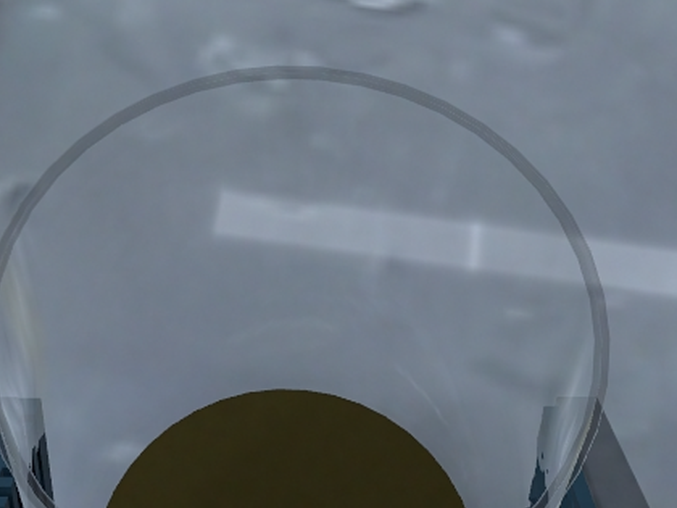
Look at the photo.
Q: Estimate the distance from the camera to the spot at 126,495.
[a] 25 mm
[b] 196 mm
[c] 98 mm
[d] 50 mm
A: [b] 196 mm
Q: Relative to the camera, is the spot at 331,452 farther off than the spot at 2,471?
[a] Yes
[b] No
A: [a] Yes
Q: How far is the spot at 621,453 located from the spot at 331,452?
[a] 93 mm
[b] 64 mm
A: [b] 64 mm
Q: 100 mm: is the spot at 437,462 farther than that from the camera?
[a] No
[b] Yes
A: [b] Yes
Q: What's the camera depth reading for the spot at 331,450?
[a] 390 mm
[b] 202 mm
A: [b] 202 mm
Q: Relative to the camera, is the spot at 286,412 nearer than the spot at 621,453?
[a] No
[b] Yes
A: [a] No
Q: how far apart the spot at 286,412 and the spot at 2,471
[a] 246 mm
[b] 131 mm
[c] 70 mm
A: [c] 70 mm
